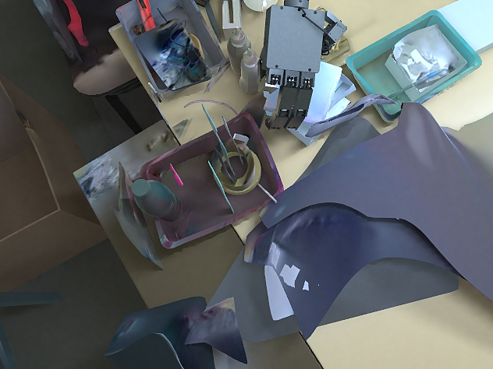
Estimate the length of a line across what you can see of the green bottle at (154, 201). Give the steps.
Physical size ≈ 6.4 cm
Edges: (148, 214), (164, 184)
Size in pixels = √((164 - 148)² + (214 - 184)²) = 34 px
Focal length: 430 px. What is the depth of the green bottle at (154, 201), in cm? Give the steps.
Distance = focal length · physical size / size in pixels = 430 · 6.4 / 34 = 80.9 cm
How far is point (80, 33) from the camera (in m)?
1.22
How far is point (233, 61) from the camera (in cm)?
95.3
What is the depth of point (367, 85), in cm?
92.8
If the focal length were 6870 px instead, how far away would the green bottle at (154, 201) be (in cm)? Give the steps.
Distance = focal length · physical size / size in pixels = 6870 · 6.4 / 34 = 1293.2 cm
